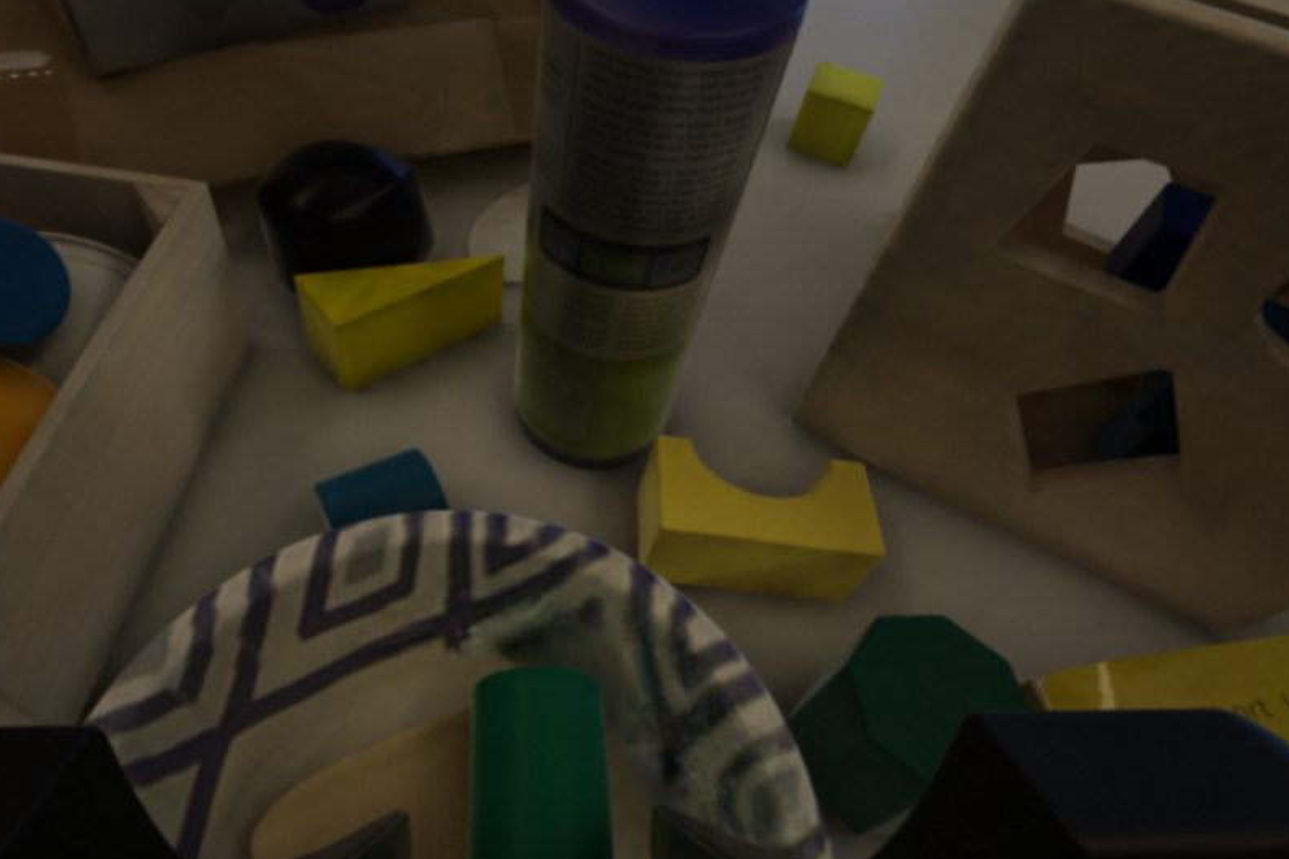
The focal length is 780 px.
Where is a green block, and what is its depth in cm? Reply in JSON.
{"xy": [559, 763], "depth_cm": 15.2}
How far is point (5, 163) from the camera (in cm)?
20.9
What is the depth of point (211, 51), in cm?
26.4
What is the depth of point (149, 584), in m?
0.21
